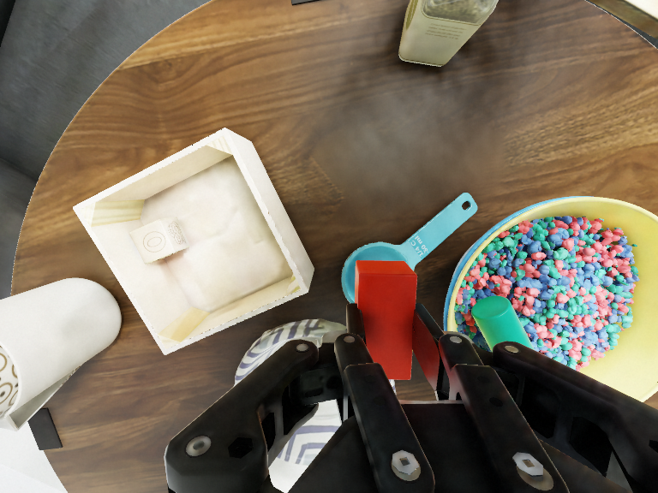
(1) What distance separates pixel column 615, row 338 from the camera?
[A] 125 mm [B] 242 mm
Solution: [B] 242 mm
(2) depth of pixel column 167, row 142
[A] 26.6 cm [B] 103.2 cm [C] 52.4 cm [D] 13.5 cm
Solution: [A] 26.6 cm
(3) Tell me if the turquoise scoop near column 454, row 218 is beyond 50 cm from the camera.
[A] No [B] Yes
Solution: [A] No
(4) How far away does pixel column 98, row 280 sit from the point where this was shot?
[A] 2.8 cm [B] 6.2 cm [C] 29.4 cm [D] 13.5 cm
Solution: [C] 29.4 cm
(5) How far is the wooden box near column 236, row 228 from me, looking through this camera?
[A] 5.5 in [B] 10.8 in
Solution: [B] 10.8 in
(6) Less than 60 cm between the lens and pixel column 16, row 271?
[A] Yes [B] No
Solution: [A] Yes
